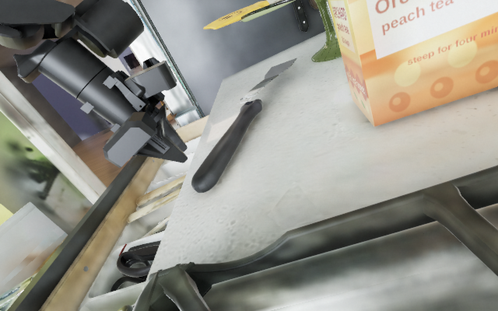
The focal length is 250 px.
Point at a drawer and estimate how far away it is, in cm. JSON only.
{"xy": [122, 195], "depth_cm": 52.0}
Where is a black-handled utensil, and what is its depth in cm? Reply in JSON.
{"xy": [219, 155], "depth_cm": 25.7}
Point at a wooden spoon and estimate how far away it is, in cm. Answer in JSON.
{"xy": [145, 211], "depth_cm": 49.6}
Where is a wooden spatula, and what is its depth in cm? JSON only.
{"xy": [146, 197], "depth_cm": 54.4}
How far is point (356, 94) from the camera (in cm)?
23.8
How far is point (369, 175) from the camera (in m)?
0.17
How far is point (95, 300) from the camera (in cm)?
35.5
